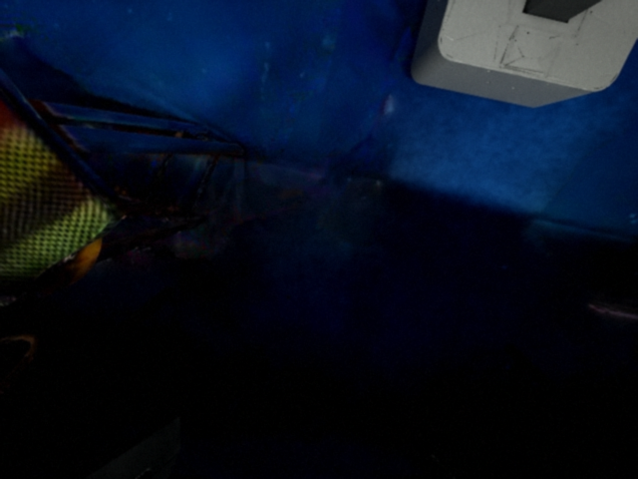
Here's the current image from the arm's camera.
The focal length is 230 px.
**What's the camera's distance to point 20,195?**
about 278 millimeters

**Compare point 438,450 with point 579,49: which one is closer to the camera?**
point 438,450

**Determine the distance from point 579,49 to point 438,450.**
about 987 millimeters

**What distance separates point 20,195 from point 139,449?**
about 396 millimeters

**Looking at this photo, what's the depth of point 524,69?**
about 597 millimeters

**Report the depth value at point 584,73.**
about 599 millimeters

